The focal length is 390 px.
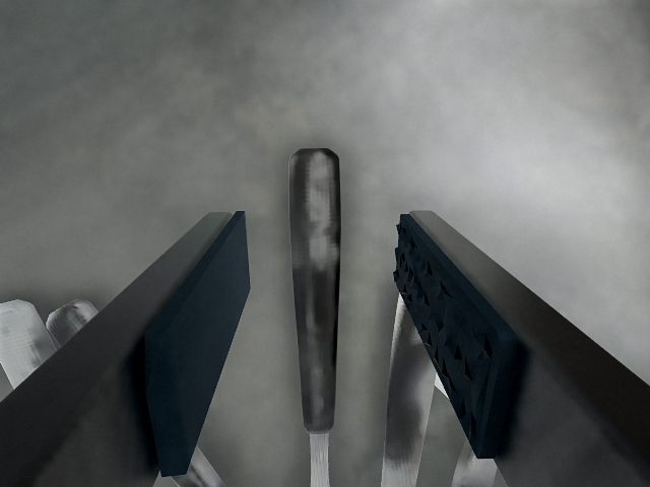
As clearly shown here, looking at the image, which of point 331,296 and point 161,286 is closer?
point 161,286

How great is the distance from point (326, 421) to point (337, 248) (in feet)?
0.21

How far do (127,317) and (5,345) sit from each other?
0.385 feet

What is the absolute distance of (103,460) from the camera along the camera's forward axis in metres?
0.04

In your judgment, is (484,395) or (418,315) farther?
(418,315)

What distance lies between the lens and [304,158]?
0.380ft

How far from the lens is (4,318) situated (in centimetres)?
12.5

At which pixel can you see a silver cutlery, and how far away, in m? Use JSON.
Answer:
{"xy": [306, 172], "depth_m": 0.117}

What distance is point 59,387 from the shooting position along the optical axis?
0.111 ft

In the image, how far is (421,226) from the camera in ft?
0.27

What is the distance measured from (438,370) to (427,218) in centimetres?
3.4

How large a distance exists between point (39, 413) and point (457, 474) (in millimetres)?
158

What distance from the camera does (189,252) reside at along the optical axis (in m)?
0.07

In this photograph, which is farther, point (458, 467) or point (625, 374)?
point (458, 467)

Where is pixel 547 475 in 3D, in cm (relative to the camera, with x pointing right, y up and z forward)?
(2.1, -2.2, 3.7)

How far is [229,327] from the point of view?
0.07 m

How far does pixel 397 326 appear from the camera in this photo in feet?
0.43

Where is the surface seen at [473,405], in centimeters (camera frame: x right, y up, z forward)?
(1.9, -2.1, 4.9)
